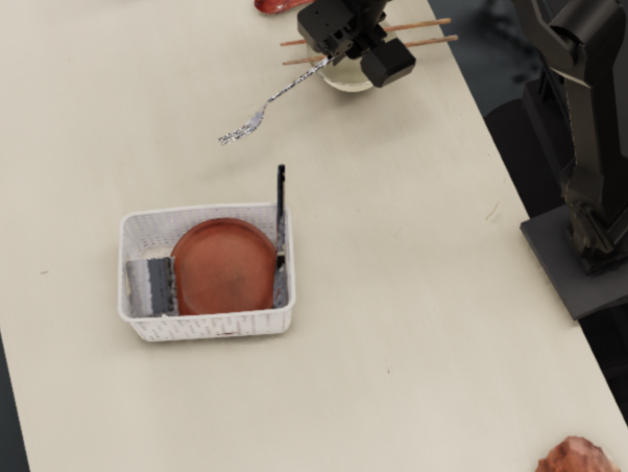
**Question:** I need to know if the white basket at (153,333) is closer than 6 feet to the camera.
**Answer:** yes

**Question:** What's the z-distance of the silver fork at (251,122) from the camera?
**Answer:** Approximately 4.9 feet.

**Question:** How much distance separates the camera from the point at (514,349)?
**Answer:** Roughly 4.9 feet.

